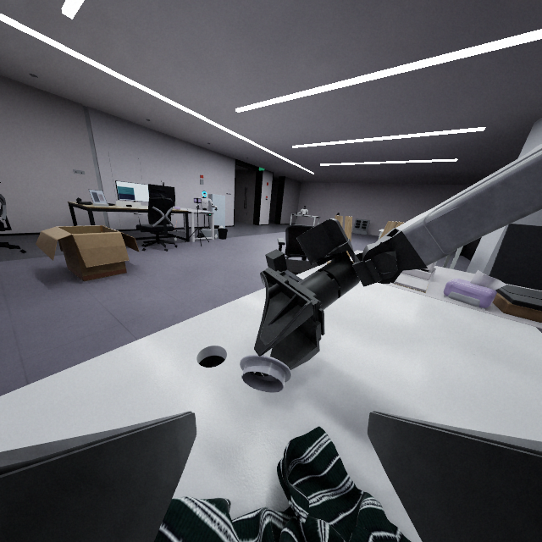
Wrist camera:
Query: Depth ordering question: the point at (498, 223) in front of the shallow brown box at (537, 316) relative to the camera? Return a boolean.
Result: true
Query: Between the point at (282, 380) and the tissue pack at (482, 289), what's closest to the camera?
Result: the point at (282, 380)
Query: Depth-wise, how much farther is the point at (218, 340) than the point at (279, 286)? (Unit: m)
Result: 0.121 m
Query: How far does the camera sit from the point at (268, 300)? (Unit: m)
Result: 0.242 m
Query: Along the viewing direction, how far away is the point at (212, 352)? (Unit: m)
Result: 0.367 m
